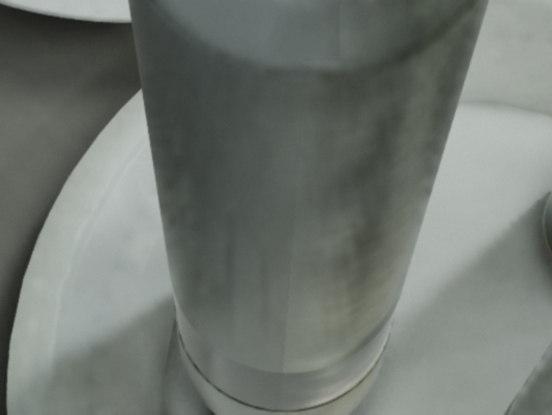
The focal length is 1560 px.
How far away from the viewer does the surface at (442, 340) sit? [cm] 39.4 centimetres
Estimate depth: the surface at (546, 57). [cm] 41.2 centimetres
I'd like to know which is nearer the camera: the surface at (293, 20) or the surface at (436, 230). The surface at (293, 20)
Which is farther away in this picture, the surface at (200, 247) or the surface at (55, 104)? The surface at (55, 104)
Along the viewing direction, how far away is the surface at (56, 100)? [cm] 42.0 centimetres
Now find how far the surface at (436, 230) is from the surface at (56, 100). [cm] 10.7 centimetres
